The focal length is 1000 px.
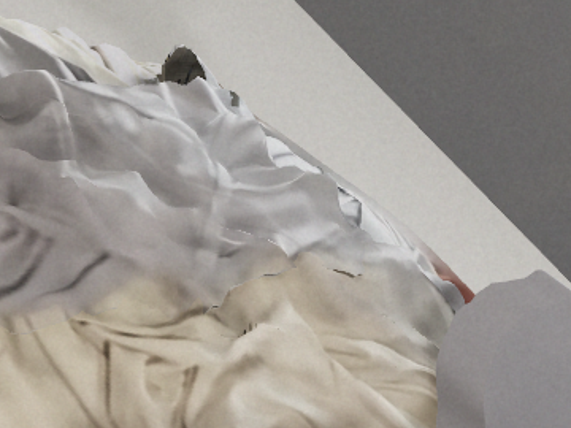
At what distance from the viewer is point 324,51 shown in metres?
1.23

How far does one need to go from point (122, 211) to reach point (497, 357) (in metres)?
0.23

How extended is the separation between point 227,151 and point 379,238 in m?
0.12

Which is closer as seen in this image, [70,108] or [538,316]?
[538,316]

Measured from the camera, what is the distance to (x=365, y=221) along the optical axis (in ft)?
1.85

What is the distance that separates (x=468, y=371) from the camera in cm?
22.0

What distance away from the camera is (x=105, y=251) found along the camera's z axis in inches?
16.58

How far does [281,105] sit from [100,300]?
59.0 centimetres

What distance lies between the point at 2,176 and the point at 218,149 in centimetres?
11.2

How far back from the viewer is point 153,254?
0.43m

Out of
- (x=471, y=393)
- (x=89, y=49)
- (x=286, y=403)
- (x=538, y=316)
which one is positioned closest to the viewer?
(x=471, y=393)

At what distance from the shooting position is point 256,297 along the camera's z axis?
1.501ft

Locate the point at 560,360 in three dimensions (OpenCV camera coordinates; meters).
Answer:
(0.070, 0.037, 0.251)

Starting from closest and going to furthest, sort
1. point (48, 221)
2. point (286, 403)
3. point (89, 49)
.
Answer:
point (48, 221) < point (286, 403) < point (89, 49)

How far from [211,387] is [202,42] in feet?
1.92

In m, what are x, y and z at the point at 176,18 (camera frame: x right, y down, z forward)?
(-0.101, -0.183, 0.951)

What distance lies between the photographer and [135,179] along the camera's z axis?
1.458ft

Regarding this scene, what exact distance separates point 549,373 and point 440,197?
0.92m

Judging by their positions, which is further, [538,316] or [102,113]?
[102,113]

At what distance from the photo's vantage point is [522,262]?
121.9cm

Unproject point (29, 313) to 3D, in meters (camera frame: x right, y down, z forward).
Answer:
(-0.102, 0.040, 0.408)

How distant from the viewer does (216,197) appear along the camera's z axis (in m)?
0.48
